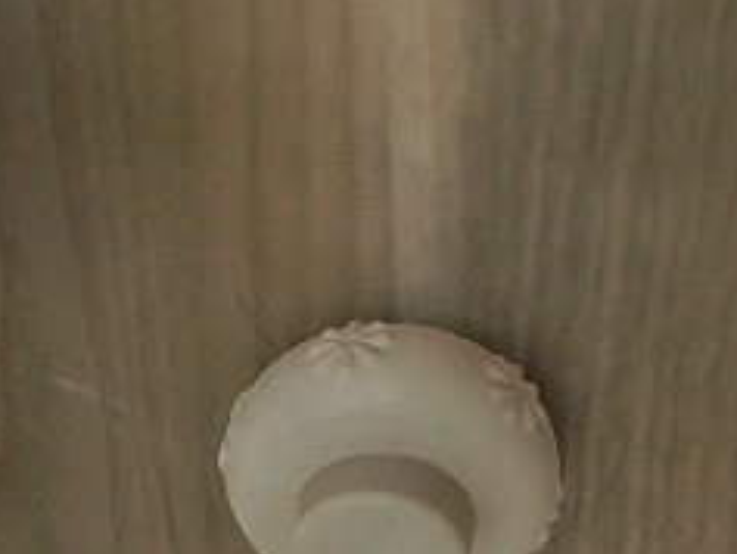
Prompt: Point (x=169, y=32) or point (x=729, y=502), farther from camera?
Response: Probably point (x=729, y=502).

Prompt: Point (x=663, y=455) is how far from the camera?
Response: About 7.0 inches from the camera.

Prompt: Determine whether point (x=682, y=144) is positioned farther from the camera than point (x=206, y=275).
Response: No.

